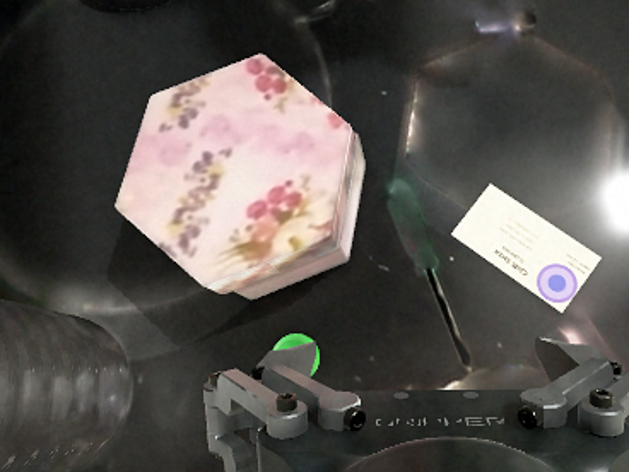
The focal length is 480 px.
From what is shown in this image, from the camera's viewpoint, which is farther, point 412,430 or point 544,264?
point 544,264

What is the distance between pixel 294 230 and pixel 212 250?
5.0cm

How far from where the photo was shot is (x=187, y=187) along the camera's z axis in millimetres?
307

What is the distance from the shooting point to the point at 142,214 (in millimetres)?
307

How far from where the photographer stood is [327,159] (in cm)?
29.3

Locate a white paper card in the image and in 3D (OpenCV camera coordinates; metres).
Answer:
(564, 272), at (0.172, 0.025, 0.312)

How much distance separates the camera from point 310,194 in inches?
11.38

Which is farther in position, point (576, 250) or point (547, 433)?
point (576, 250)

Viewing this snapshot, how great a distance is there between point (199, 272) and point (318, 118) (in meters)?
0.12

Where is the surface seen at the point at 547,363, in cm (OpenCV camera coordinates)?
(9.7, 5.3, 18.9)

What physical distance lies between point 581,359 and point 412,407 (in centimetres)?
7.2

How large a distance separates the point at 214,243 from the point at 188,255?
16 millimetres

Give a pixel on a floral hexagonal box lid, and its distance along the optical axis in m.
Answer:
(207, 173), 0.306 m

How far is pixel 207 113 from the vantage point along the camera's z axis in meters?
0.32

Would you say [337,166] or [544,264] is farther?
[544,264]

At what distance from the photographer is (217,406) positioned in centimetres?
15.3

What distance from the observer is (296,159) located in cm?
29.7

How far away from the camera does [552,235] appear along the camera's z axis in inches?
12.63

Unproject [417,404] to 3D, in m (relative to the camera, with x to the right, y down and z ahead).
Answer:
(0.029, 0.047, 0.130)
